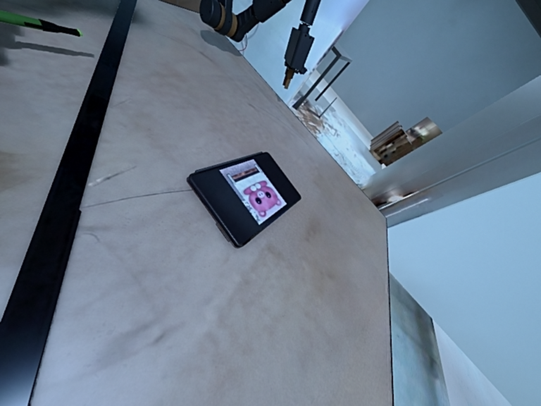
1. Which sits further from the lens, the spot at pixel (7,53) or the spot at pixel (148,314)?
The spot at pixel (7,53)
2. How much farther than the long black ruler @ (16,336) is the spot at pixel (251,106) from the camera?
17.9 inches
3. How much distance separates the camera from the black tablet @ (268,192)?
17.3 inches
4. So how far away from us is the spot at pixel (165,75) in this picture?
17.5 inches
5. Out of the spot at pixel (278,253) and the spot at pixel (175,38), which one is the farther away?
The spot at pixel (175,38)
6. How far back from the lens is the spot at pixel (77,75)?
12.5 inches
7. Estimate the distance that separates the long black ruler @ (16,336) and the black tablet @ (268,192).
15.1 inches
